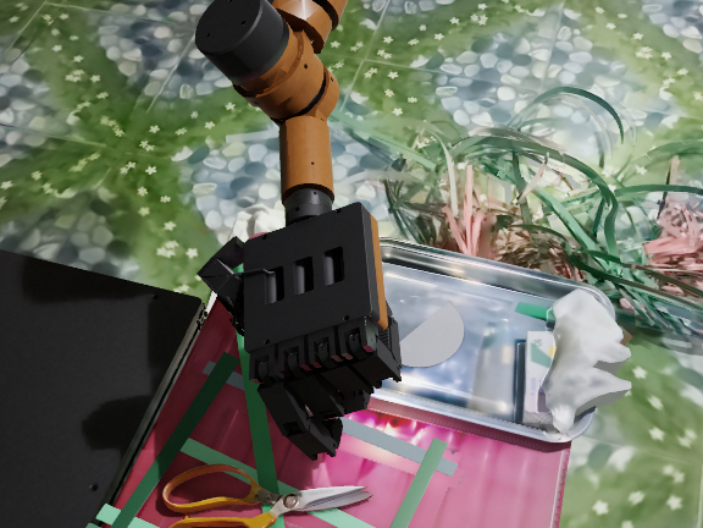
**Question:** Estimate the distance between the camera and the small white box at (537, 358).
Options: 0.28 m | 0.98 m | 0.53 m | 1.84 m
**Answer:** 0.98 m

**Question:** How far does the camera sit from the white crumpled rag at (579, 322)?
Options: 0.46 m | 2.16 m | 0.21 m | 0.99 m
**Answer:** 0.99 m

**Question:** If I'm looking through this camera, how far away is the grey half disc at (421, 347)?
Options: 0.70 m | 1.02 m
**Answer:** 1.02 m

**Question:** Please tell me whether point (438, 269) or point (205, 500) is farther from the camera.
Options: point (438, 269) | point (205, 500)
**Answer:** point (438, 269)

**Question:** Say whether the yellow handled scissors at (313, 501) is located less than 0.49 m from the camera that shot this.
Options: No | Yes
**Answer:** No

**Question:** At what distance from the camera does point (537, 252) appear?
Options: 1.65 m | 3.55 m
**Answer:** 1.65 m

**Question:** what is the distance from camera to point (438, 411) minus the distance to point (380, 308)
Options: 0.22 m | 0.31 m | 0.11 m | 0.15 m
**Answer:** 0.15 m

